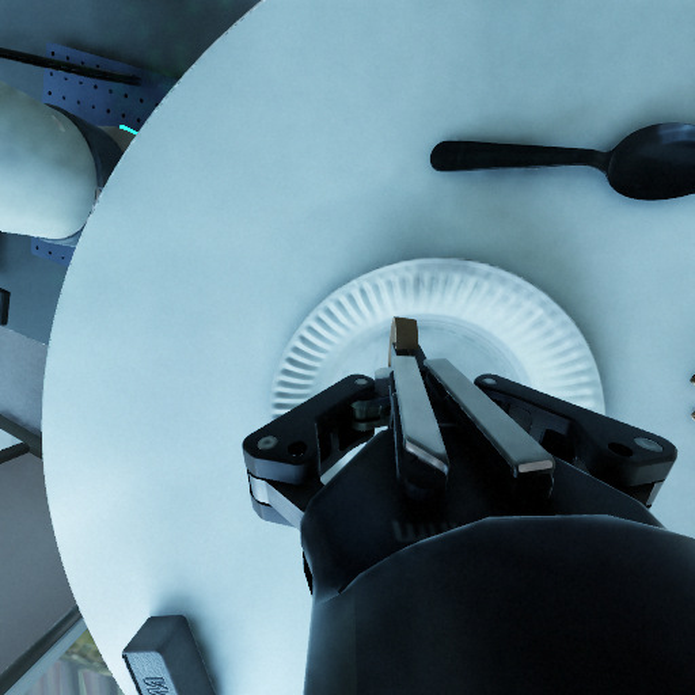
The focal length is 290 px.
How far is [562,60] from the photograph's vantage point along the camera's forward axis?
170mm

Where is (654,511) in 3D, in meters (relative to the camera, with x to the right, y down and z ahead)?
(0.212, 0.113, 0.201)

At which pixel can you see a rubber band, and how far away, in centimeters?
(405,327), 15.8 centimeters

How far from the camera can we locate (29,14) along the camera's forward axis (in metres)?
0.428

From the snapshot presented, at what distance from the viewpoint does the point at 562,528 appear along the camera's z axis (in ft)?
0.118

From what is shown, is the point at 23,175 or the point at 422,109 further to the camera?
the point at 23,175

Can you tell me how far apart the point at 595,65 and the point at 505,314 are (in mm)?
148

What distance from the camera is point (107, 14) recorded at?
16.08 inches

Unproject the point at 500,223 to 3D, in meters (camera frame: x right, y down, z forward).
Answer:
(0.099, -0.080, 0.188)

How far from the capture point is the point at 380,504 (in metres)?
0.069

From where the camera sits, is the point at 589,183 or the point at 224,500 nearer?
the point at 589,183

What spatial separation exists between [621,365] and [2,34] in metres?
0.887

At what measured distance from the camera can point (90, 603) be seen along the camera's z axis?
31.2cm

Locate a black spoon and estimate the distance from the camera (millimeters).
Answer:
[665,174], 167 millimeters

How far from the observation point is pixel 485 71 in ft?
0.580

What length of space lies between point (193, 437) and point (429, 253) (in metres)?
0.245

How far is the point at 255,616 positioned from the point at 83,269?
0.350 meters

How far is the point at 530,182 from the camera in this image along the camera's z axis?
0.182 m

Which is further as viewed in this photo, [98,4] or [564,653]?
[98,4]
